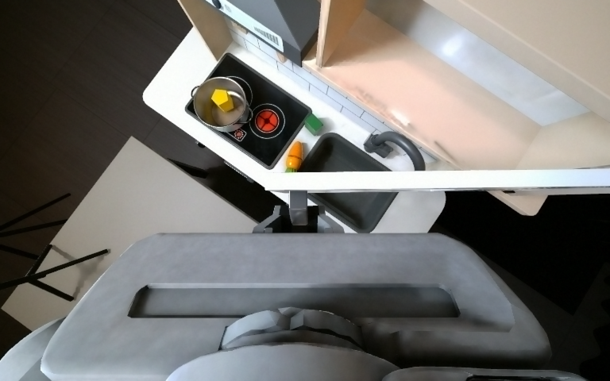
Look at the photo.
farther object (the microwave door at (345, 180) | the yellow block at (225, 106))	the yellow block
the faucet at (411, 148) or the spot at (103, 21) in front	the faucet at (411, 148)
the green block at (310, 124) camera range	47.8 centimetres
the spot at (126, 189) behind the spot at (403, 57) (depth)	36.4 centimetres
